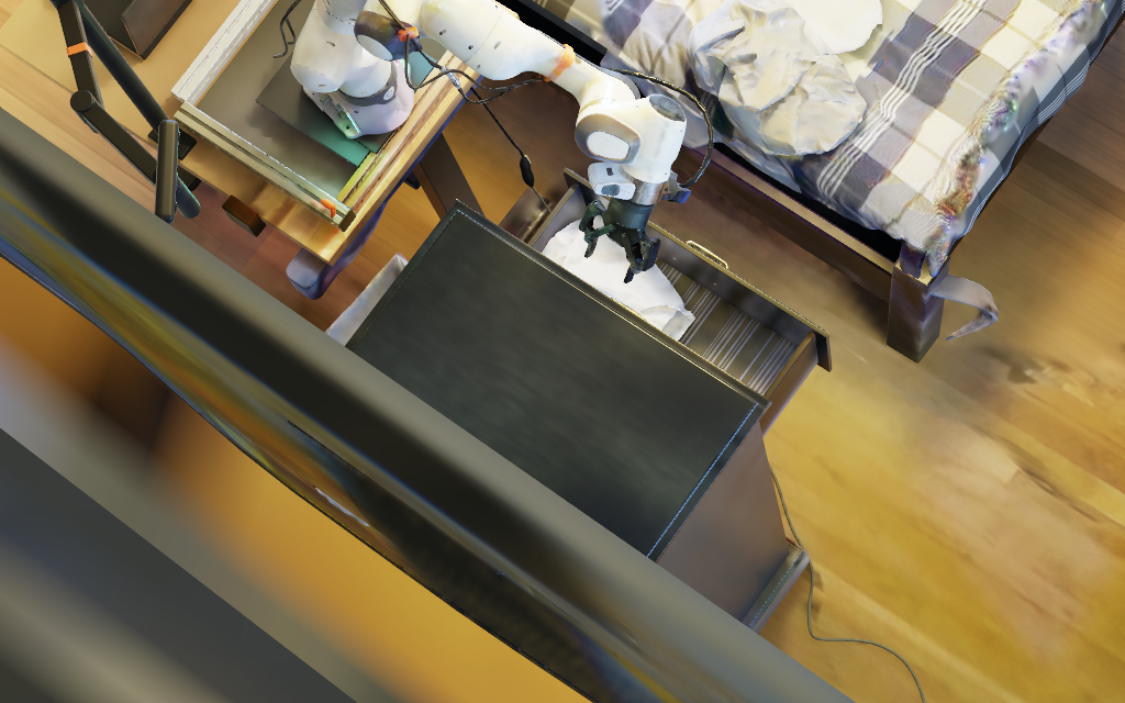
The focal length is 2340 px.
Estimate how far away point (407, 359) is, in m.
4.06
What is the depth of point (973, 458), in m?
5.08
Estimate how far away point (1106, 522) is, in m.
4.99
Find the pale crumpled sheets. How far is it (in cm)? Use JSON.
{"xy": [782, 64], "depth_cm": 461.5}
